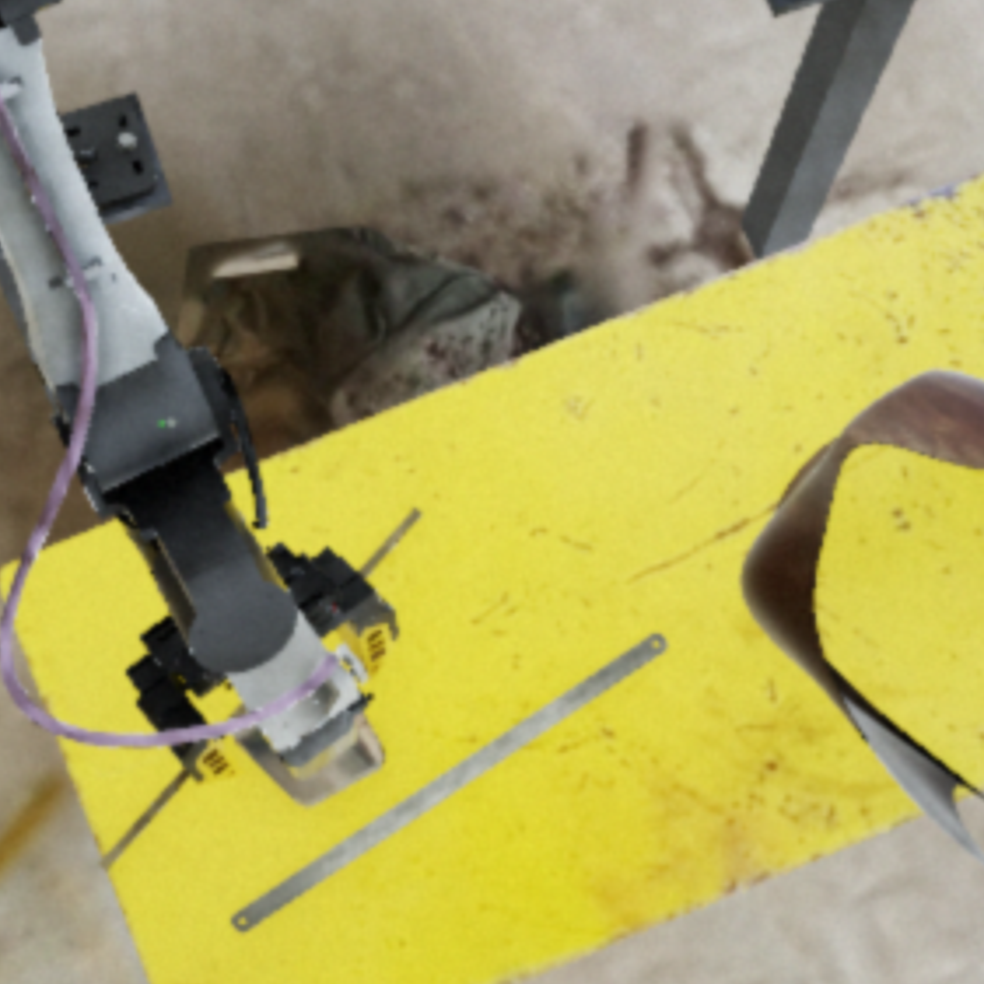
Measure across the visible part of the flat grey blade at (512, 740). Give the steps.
Physical size ≈ 30.4 cm
Endpoints: (235, 926), (665, 638)
Size in the image = √((665 - 235)² + (926 - 638)²) = 518 px
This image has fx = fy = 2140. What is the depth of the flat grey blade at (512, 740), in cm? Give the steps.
Distance = focal length · physical size / size in the image = 2140 · 30.4 / 518 = 125.6 cm
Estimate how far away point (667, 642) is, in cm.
126.3
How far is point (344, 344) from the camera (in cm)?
184.1
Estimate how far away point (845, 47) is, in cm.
151.6
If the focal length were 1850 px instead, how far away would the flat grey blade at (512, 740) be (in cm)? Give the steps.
Distance = focal length · physical size / size in the image = 1850 · 30.4 / 518 = 108.6 cm
